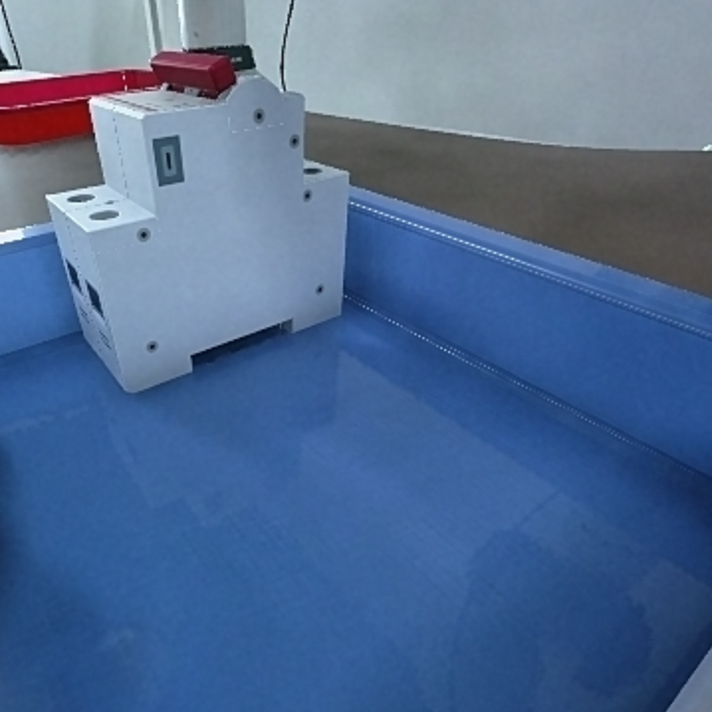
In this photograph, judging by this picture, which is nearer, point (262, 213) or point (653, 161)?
point (262, 213)

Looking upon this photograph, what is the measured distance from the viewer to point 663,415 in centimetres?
12.7

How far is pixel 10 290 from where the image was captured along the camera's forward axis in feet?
0.463

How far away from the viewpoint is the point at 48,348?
0.149 m

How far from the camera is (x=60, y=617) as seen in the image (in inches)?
3.18

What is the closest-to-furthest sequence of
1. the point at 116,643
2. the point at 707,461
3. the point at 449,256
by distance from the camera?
the point at 116,643, the point at 707,461, the point at 449,256

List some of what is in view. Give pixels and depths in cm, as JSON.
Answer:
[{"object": "white circuit breaker", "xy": [219, 187], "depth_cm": 12.7}]

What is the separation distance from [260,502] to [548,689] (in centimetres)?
5.8

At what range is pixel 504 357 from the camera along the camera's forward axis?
0.496 ft

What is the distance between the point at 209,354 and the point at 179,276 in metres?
0.032

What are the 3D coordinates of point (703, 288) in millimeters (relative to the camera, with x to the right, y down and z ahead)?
(121, -23, 217)

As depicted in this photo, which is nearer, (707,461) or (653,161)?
(707,461)

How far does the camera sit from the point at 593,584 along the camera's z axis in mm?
100

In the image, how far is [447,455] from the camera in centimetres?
12.5

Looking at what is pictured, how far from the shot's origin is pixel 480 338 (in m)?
0.155

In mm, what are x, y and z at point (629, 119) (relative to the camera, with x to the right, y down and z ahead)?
(417, -371, 951)

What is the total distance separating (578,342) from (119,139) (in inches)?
4.74

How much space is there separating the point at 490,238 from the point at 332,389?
61 millimetres
